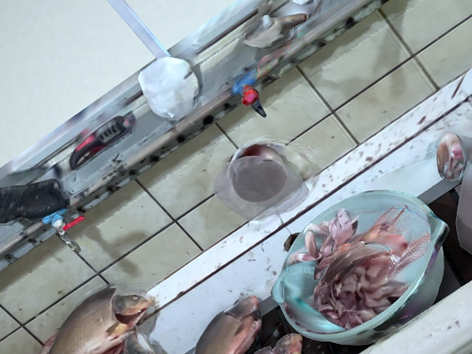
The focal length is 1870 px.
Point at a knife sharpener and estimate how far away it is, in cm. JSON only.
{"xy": [83, 153], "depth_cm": 461.5}
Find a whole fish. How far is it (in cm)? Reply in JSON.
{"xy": [243, 326], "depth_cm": 483.3}
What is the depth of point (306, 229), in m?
4.739
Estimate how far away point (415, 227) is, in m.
4.545
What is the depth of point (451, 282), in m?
4.581
